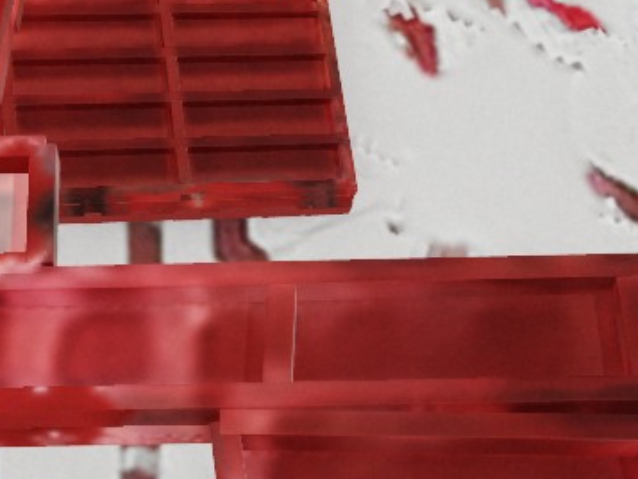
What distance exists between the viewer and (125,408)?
86mm

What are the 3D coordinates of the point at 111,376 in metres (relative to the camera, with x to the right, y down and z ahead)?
(-0.009, 0.006, 0.089)

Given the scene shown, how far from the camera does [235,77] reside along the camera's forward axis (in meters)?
0.222

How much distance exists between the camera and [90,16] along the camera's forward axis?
22.2 cm

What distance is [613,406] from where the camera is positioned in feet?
0.285

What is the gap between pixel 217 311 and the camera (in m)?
0.091

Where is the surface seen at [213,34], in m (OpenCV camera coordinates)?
(-0.012, -0.024, 0.225)

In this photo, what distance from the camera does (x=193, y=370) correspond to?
8.9 cm

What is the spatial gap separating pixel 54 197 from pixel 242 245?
12.6cm

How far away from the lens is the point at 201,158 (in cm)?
21.7

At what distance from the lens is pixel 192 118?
0.219 m

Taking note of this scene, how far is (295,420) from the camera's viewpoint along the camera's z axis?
86mm

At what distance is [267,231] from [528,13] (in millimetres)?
46

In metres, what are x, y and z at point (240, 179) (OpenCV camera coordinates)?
(-0.009, -0.007, 0.217)
